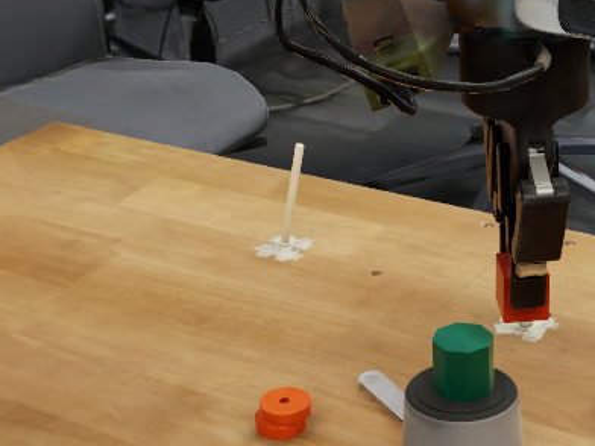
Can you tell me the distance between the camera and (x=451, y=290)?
1.153m

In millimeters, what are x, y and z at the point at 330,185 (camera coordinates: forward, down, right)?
(1368, -36, 32)

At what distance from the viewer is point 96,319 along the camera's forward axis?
3.777 ft

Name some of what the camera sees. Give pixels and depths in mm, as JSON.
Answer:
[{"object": "red cube", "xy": [501, 273], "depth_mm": 845}]

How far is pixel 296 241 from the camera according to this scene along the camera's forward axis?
49.39 inches

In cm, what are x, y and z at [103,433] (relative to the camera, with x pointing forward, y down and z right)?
(99.5, 15.0, -13.7)

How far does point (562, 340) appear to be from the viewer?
1066 millimetres

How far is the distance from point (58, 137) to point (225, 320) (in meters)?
0.483

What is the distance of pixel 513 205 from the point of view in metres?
0.807

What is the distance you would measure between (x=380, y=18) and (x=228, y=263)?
489mm

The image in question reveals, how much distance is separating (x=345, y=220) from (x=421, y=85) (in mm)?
633

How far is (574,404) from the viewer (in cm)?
98.4

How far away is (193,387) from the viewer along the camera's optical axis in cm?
104.3

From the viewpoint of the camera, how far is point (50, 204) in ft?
4.506
